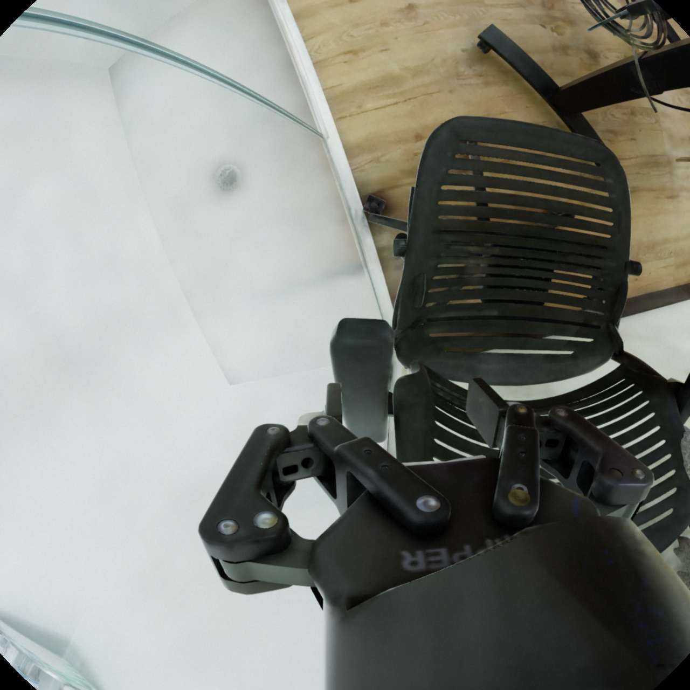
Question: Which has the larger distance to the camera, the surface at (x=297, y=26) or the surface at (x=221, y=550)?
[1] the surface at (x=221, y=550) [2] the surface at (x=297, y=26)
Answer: [2]

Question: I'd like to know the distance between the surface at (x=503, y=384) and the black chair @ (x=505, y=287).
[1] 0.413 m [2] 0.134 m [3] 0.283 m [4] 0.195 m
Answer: [4]

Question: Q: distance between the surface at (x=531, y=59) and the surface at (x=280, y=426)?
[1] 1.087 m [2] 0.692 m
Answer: [1]

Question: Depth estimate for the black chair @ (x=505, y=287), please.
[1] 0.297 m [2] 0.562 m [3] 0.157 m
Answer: [2]

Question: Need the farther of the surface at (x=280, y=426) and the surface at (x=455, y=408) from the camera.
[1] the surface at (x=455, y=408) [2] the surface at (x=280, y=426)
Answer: [1]

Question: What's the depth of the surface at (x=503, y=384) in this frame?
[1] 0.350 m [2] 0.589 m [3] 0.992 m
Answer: [2]

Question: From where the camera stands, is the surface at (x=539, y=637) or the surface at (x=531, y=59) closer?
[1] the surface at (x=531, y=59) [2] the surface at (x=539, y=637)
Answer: [2]

